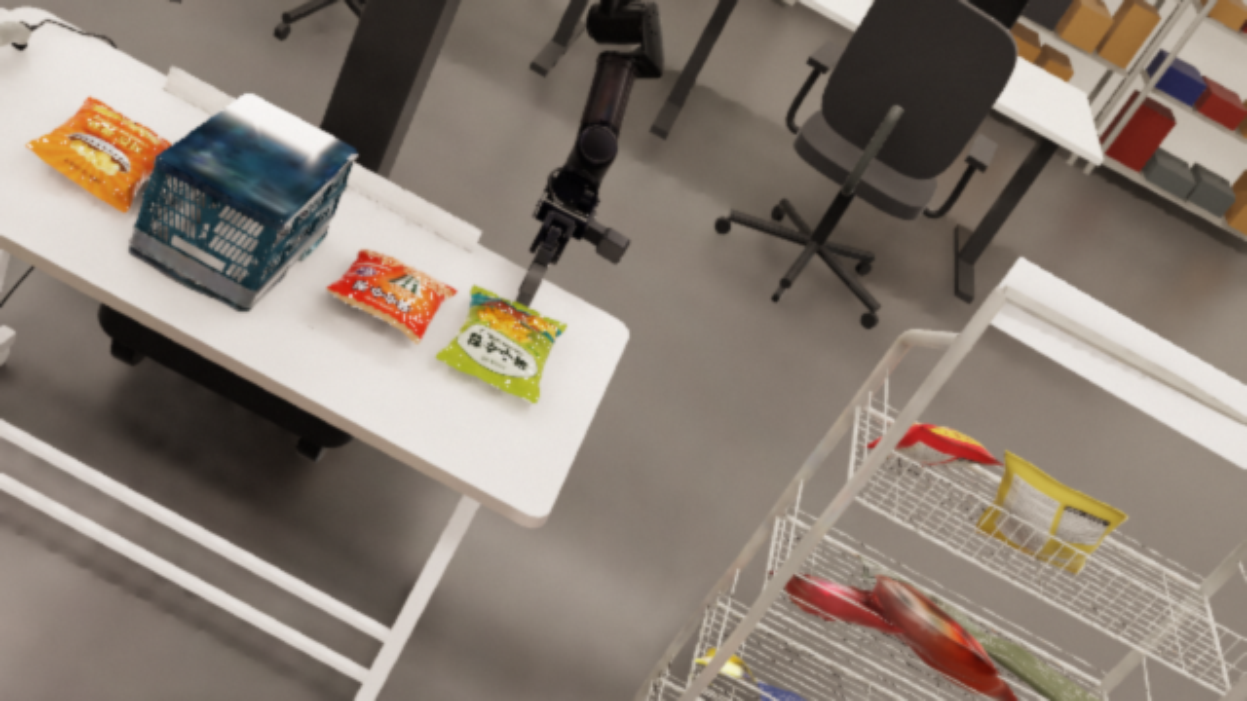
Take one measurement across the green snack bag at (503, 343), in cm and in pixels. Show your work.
Real size ≈ 14.3 cm
Edge pixels: (461, 325), (545, 361)
Apparent size = √((545 − 461)² + (361 − 325)²) = 91 px
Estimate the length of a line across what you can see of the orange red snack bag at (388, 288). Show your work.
Real size ≈ 15.4 cm
Edge pixels: (350, 266), (434, 315)
Apparent size = √((434 − 350)² + (315 − 266)²) = 97 px
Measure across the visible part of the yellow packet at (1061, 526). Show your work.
Real size ≈ 16.9 cm
Edge pixels: (995, 493), (1098, 545)
Apparent size = √((1098 − 995)² + (545 − 493)²) = 115 px
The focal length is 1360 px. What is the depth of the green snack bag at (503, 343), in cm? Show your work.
Depth = focal length × real size ÷ apparent size = 1360 × 14.3 ÷ 91 = 213.7 cm
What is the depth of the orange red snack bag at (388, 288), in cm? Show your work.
Depth = focal length × real size ÷ apparent size = 1360 × 15.4 ÷ 97 = 215.9 cm
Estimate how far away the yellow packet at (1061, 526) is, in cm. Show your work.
Depth = focal length × real size ÷ apparent size = 1360 × 16.9 ÷ 115 = 199.9 cm
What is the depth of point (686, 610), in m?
3.073
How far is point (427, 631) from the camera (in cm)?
268.9
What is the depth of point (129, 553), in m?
2.296
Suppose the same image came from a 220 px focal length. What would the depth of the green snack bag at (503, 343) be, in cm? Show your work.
Depth = focal length × real size ÷ apparent size = 220 × 14.3 ÷ 91 = 34.6 cm
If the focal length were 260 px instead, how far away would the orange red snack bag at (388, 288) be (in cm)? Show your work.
Depth = focal length × real size ÷ apparent size = 260 × 15.4 ÷ 97 = 41.3 cm
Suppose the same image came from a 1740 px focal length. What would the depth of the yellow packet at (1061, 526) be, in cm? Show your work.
Depth = focal length × real size ÷ apparent size = 1740 × 16.9 ÷ 115 = 255.7 cm
